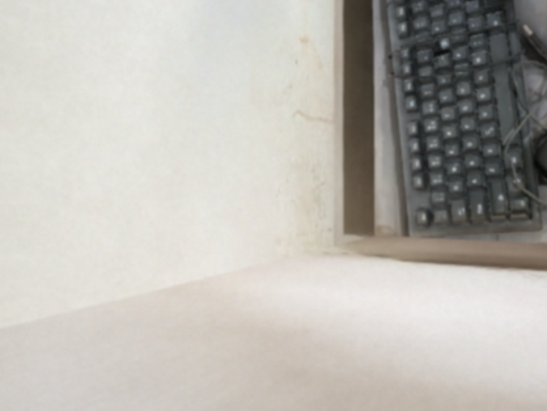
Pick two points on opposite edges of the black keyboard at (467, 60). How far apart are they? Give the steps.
Real span ~ 12.9 cm
Edge pixels: (394, 69), (520, 55)
Apparent span = sqrt((520 - 394)**2 + (69 - 55)**2) = 127 px
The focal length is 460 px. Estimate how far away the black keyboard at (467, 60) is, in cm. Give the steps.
Distance from the camera = focal length * real span / apparent span = 460 * 12.9 / 127 = 46.7 cm
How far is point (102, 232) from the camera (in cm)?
30.7
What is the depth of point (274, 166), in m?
0.505
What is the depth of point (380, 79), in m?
0.537
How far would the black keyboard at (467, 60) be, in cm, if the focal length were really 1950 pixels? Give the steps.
Distance from the camera = focal length * real span / apparent span = 1950 * 12.9 / 127 = 198.1 cm
